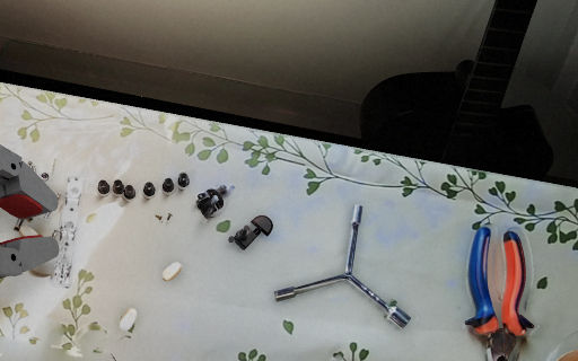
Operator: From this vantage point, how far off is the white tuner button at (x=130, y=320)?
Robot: 66.9 centimetres.
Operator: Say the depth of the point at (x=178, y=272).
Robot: 69.0 centimetres.
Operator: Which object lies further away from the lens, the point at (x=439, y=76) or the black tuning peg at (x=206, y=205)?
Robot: The point at (x=439, y=76).
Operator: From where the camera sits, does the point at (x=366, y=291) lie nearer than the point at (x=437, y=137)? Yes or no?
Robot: Yes.
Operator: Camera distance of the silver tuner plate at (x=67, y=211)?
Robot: 69.9 centimetres.
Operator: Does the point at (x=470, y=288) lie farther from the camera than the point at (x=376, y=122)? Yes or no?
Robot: No.
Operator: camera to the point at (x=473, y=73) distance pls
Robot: 96.4 centimetres.
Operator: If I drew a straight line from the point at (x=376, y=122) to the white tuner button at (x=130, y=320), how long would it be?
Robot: 50.2 centimetres.
